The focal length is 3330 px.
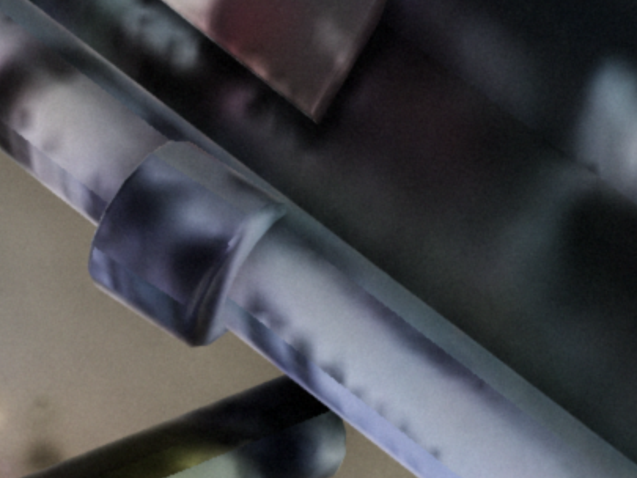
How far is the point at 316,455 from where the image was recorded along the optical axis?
0.31 meters

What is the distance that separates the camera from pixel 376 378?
0.30 m

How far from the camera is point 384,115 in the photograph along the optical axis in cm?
32.3

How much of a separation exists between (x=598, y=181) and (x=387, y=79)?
0.02m

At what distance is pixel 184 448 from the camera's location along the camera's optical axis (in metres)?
0.30

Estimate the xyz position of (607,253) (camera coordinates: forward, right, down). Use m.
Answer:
(0.315, 0.027, 0.001)

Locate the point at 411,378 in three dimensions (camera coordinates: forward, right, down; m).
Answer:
(0.299, 0.008, 0.012)

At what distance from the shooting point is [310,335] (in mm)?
302

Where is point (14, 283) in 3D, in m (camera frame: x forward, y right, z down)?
(0.365, -0.033, 0.005)

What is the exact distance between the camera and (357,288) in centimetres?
30.2

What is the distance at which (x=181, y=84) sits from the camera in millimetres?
328

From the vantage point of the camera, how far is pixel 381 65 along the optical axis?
0.32 metres

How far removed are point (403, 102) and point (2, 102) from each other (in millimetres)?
39

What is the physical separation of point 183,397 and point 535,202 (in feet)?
0.19

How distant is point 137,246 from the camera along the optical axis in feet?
0.99
